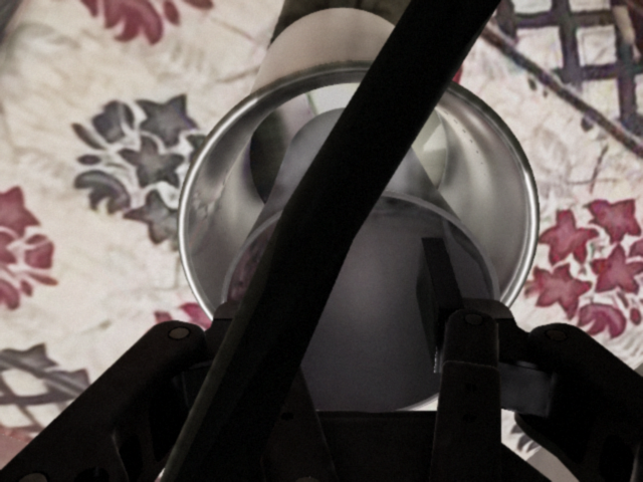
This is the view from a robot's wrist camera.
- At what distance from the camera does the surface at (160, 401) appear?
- Roughly 16.5 cm.
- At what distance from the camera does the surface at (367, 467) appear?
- Roughly 12.4 cm.
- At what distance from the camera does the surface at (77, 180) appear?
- Roughly 40.5 cm.
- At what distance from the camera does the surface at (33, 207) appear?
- Roughly 41.3 cm.
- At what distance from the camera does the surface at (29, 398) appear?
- Roughly 48.4 cm.
